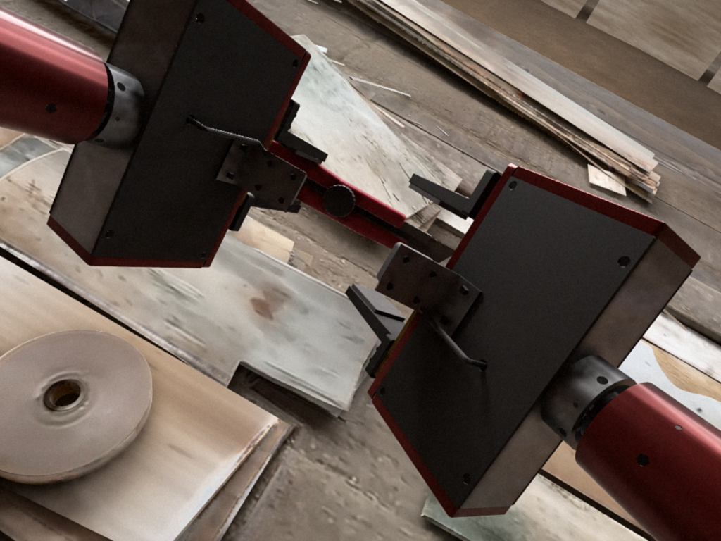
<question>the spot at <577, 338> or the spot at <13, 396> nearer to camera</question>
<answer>the spot at <577, 338></answer>
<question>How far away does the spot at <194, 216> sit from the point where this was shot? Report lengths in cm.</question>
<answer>It's 26.6 centimeters away.</answer>
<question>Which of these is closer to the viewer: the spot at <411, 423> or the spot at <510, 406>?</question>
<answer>The spot at <510, 406> is nearer.</answer>
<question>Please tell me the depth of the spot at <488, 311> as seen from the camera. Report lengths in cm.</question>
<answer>Looks like 21.4 centimeters.</answer>
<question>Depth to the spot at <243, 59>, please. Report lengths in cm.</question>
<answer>Around 23.3 centimeters.</answer>
